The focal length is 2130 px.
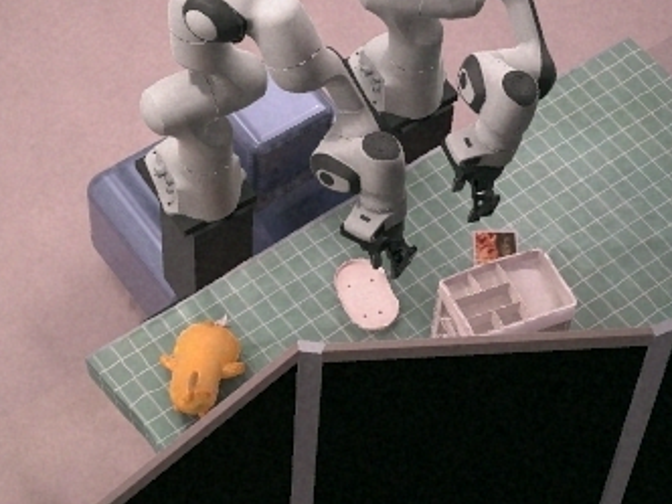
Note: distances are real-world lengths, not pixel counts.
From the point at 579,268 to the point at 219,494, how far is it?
4.511 feet

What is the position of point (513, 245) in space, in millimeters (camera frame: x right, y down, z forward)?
(357, -12, 4310)

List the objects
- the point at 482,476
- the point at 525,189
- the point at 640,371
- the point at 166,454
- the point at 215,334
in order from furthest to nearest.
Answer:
the point at 525,189 > the point at 215,334 > the point at 482,476 > the point at 640,371 > the point at 166,454

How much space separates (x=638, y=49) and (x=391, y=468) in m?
1.620

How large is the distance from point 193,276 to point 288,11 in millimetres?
876

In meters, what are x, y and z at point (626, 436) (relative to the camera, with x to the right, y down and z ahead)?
(0.442, 0.280, 3.267)

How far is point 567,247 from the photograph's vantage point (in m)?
4.311

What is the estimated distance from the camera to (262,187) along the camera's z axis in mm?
4499

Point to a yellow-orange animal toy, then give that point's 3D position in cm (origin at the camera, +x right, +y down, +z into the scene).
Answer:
(211, 357), at (-23.5, 19.9, 402.8)

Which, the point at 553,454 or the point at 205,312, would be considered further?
the point at 205,312

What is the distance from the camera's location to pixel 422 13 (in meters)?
4.198

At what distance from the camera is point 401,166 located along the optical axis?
12.758 ft

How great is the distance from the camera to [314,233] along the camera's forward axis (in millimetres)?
4311

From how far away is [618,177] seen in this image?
14.501 ft

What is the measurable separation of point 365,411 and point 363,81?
1476 mm

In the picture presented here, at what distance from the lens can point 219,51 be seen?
3910 millimetres

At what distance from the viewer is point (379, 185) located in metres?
3.892

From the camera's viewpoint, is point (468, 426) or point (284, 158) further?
point (284, 158)
